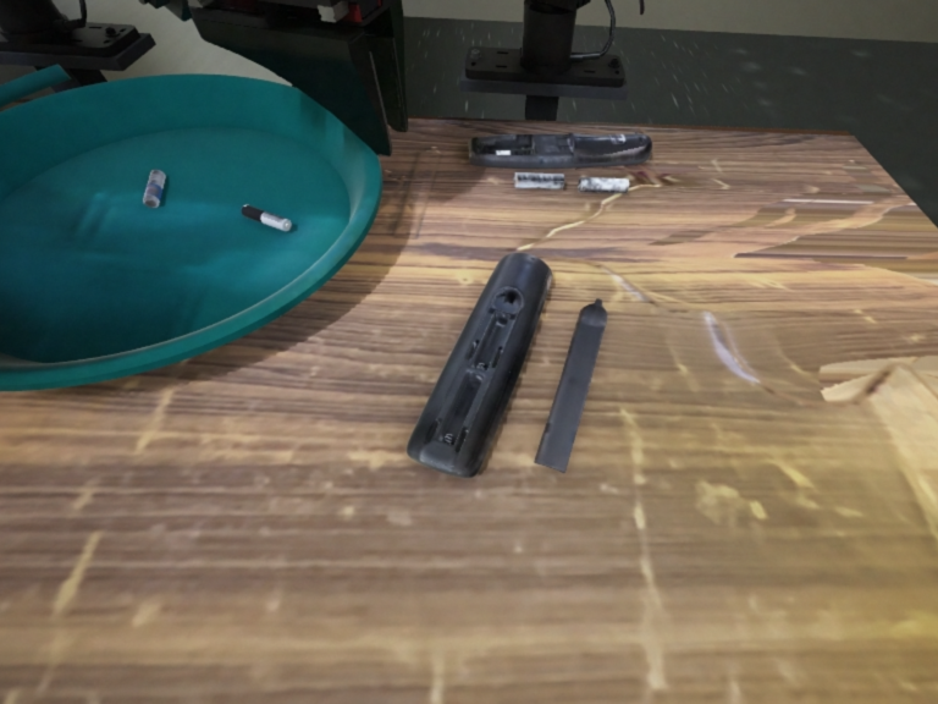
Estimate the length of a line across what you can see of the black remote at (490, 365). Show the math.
Real size: about 4.9 cm
Opposite edges: (453, 348), (517, 378)
Apparent size = sqrt((517 - 453)^2 + (378 - 348)^2) = 71 px
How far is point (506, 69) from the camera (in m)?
0.50
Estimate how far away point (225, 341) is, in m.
0.25
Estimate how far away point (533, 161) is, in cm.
41.9
